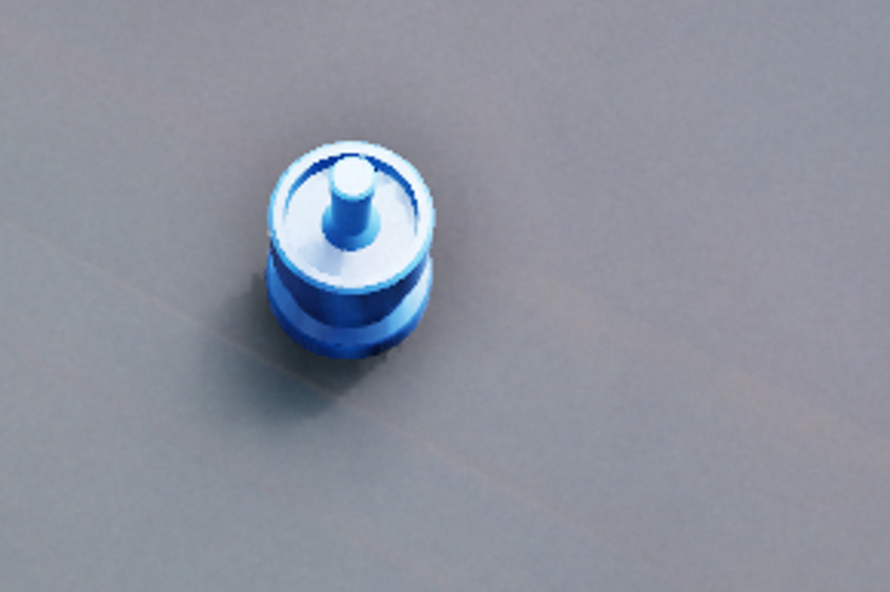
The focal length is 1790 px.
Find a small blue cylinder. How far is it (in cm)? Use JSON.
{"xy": [348, 286], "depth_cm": 14.0}
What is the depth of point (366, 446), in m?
0.15
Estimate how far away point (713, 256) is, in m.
0.16
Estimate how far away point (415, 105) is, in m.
0.16
